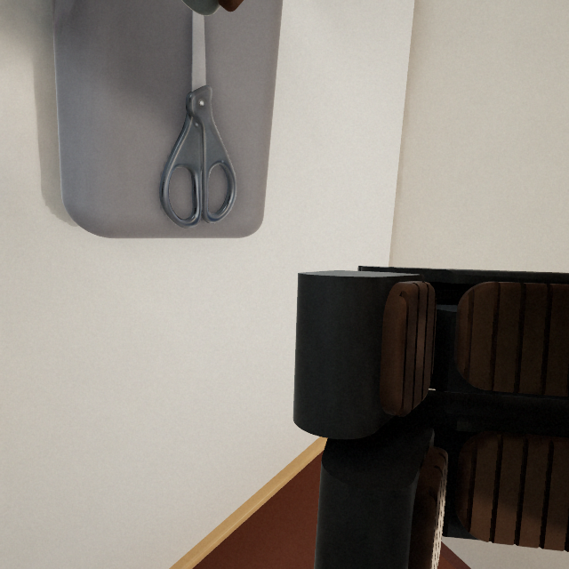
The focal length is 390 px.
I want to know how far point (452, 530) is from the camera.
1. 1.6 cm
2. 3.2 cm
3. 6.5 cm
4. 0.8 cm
3
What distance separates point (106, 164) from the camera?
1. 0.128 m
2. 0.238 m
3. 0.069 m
2
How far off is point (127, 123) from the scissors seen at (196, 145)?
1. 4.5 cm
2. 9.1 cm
1
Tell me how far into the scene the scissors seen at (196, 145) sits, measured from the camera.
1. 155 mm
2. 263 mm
2
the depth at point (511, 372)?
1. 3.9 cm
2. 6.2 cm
2
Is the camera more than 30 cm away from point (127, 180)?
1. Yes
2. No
2
